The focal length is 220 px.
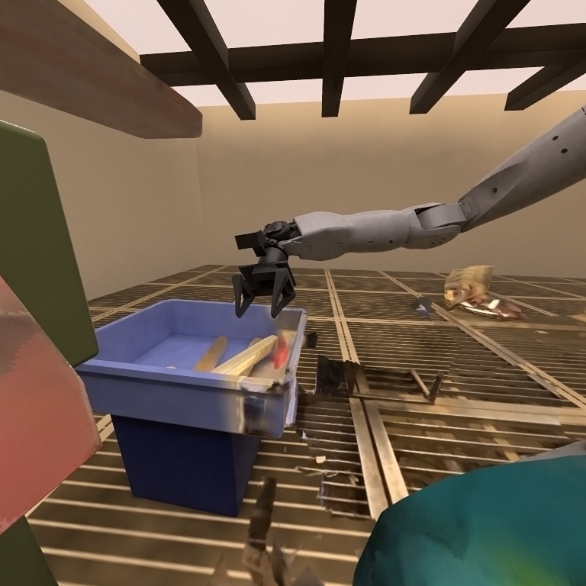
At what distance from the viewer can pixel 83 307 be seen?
25.8 centimetres

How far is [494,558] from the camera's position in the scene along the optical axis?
15.1 centimetres

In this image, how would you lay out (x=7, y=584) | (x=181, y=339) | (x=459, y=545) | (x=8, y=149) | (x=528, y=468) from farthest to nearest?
(x=181, y=339) → (x=7, y=584) → (x=528, y=468) → (x=8, y=149) → (x=459, y=545)

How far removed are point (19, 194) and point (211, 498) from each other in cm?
71.0

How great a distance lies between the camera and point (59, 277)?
23.3 centimetres

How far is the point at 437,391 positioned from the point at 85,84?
4.232ft

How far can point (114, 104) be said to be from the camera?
0.17 m

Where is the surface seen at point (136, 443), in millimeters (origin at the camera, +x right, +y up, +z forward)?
(-389, -374, 537)

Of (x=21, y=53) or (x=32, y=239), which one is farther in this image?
(x=32, y=239)

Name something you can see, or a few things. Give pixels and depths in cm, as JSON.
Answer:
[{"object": "long angular bar", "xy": [217, 353], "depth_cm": 62.1}]

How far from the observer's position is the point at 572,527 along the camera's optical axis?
0.16m

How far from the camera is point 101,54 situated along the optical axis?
119mm

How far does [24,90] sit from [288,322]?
62.3 centimetres

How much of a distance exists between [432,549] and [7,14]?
400 mm

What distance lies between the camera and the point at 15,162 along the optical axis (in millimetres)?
195

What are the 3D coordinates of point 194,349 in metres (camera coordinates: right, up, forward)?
(-0.314, -0.182, 0.694)

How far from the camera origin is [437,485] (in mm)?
205
